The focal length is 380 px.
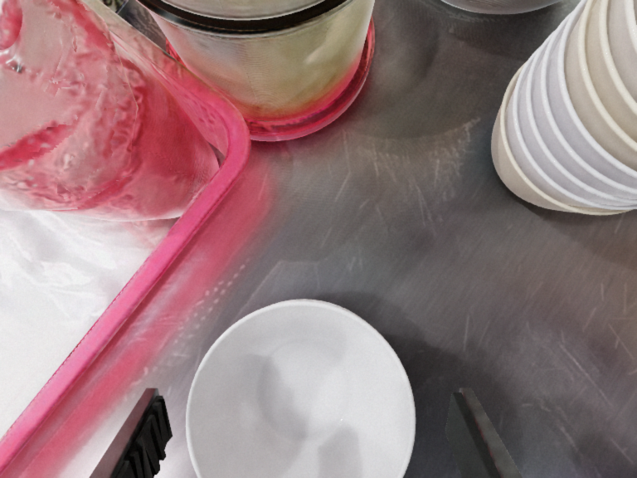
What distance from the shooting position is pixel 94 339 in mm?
174

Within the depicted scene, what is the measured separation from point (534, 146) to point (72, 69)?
182mm

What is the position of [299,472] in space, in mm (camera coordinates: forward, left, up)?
(178, 9, -110)

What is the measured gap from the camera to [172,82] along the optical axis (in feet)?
0.635

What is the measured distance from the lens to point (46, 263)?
21.3 centimetres

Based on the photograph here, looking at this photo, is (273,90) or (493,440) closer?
(493,440)

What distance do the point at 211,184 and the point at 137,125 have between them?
0.052m

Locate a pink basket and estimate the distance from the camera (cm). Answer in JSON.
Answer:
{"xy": [225, 119], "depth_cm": 18.7}

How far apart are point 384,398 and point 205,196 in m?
0.127

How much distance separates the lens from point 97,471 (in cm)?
10.1

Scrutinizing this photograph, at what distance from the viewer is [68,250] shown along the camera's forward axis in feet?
0.701

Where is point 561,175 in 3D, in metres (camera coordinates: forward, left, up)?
(0.167, -0.107, 0.028)

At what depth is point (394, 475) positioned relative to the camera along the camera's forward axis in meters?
0.151

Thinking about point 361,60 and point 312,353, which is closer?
point 312,353

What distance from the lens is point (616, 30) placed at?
119 mm

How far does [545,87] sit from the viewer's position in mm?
155

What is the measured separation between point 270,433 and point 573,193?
187 millimetres

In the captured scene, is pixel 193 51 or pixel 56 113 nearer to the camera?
pixel 56 113
